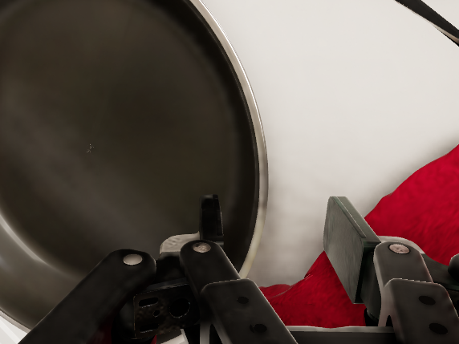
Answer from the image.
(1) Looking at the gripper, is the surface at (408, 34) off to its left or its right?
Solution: Right.
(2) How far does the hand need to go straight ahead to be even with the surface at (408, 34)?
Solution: Approx. 33 millimetres.
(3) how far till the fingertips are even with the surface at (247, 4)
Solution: Approx. 60 millimetres.
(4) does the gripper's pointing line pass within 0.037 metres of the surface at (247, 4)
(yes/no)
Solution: No.
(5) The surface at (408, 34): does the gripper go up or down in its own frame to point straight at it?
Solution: Up.
